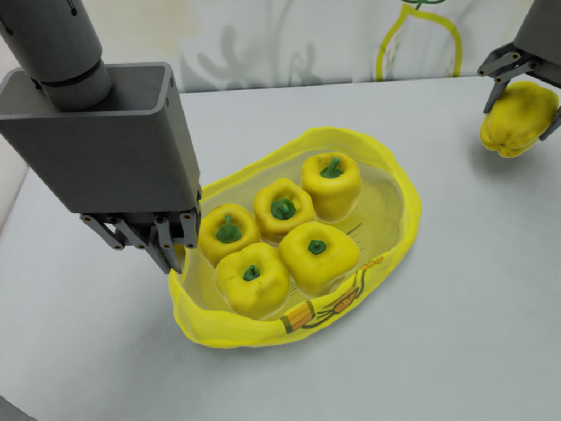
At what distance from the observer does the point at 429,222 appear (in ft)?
1.691

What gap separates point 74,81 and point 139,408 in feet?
1.121

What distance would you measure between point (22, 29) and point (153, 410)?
0.369m

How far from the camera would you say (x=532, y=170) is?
0.547 m

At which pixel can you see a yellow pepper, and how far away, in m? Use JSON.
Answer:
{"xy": [509, 125], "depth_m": 0.474}

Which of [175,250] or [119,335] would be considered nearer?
[175,250]

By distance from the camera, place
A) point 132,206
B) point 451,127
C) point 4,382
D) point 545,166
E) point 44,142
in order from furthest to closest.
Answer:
point 451,127 > point 545,166 > point 4,382 > point 132,206 > point 44,142

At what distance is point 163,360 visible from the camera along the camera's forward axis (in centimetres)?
44.7

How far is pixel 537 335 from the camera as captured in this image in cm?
43.0

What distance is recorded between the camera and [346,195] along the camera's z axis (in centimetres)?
47.2

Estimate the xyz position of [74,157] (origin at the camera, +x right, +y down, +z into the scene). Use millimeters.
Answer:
(-122, -31, 246)

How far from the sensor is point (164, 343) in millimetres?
457

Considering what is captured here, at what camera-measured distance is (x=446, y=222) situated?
1.684ft

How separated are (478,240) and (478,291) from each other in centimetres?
6.7

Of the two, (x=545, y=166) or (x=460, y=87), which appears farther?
(x=460, y=87)

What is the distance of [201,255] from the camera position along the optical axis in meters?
0.455

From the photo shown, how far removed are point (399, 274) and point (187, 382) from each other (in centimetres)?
26.2

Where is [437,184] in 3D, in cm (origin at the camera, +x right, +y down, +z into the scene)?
(20.7, -3.4, 54.7)
